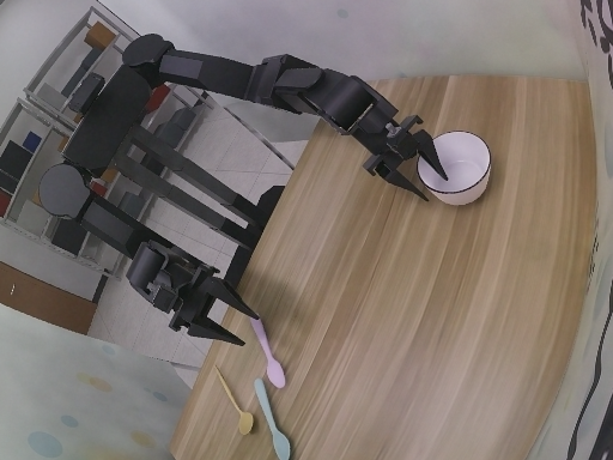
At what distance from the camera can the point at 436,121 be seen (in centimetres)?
53.6

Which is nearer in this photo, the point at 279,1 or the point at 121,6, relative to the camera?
the point at 279,1

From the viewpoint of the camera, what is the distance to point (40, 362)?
0.567m

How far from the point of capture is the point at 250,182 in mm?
2133

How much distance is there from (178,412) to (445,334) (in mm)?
812

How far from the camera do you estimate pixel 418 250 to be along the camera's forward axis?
0.456m

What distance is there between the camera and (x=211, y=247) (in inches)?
81.84

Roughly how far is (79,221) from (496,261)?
795 millimetres

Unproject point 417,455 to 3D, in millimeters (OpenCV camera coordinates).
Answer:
(144, 294, 321)

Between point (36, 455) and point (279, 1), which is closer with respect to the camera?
point (36, 455)

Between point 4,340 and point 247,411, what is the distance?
2.245 feet

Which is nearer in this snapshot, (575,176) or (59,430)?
(575,176)

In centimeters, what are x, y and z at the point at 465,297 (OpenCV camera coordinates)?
(21.5, 9.2, 38.5)

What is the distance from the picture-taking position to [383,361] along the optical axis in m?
0.412

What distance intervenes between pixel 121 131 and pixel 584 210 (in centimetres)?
90.3

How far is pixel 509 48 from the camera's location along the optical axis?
1.399 ft

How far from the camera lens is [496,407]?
0.296 meters
